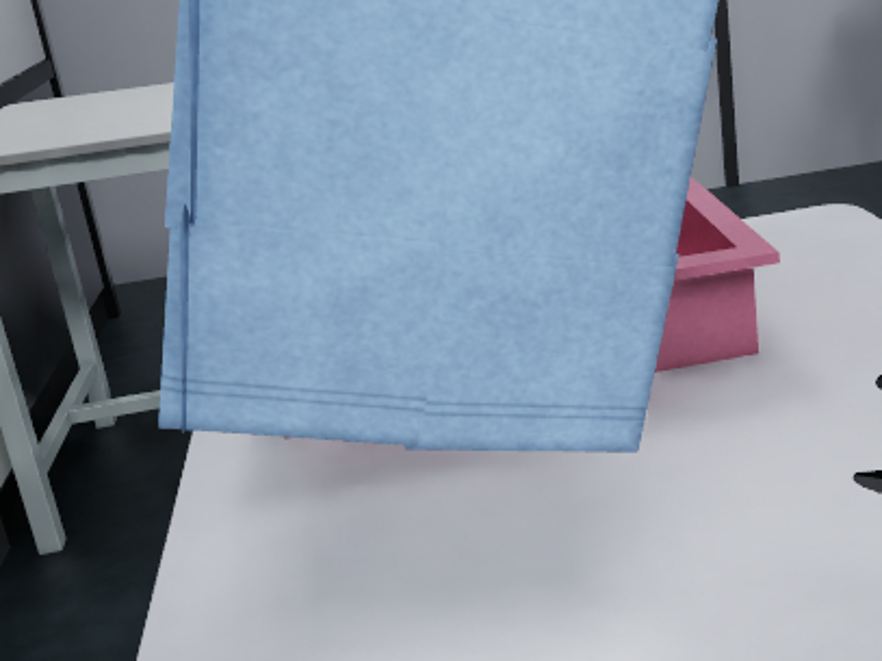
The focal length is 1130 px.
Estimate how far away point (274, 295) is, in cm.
36.0
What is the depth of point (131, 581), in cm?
195.7
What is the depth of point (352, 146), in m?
0.349
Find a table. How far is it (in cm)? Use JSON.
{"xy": [74, 137], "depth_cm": 192.2}
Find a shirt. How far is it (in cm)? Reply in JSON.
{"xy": [506, 81], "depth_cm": 35.3}
